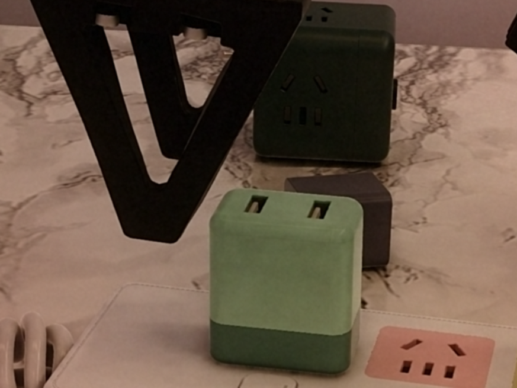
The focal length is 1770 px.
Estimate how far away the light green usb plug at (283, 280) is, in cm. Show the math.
Real size ≈ 5.0 cm
Edges: (281, 369), (286, 191)
Size in pixels = √((286 − 281)² + (369 − 191)²) = 178 px
Distance from the camera = focal length × real size ÷ size in pixels = 1770 × 5.0 ÷ 178 = 49.7 cm
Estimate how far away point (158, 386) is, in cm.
49.1
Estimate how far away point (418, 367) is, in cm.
50.7
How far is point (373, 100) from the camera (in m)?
0.731
